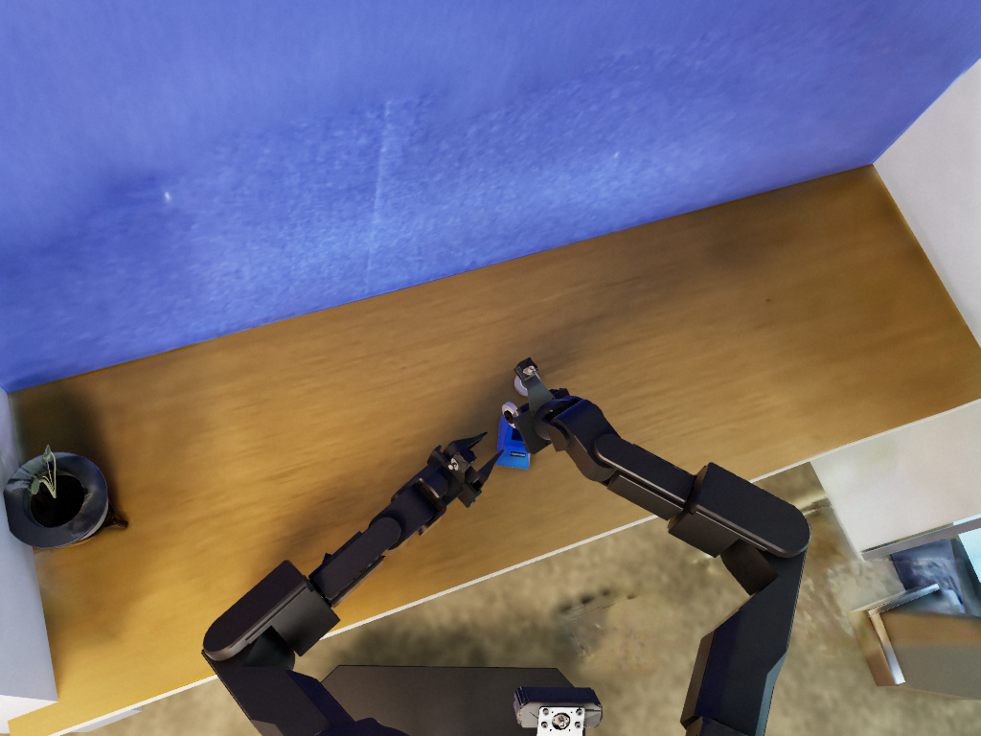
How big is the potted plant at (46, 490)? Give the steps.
True size: about 14.7 cm
Edges: (25, 462), (83, 538)
Size in pixels = sqrt((83 - 25)^2 + (538 - 462)^2) = 96 px
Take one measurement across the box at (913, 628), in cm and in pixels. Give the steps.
True size: about 26.8 cm
Edges: (913, 587), (913, 692)
Size in pixels = 692 - 587 = 105 px
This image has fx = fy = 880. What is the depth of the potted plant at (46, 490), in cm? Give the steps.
Distance = focal length * true size / size in pixels = 880 * 14.7 / 96 = 134.8 cm
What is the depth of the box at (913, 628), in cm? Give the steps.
Distance = focal length * true size / size in pixels = 880 * 26.8 / 105 = 224.6 cm
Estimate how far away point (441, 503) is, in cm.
137.1
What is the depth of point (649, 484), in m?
1.233
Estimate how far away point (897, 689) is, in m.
2.333
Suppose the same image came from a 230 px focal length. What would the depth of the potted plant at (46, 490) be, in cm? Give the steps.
Distance = focal length * true size / size in pixels = 230 * 14.7 / 96 = 35.2 cm
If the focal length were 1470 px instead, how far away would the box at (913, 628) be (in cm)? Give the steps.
Distance = focal length * true size / size in pixels = 1470 * 26.8 / 105 = 375.2 cm
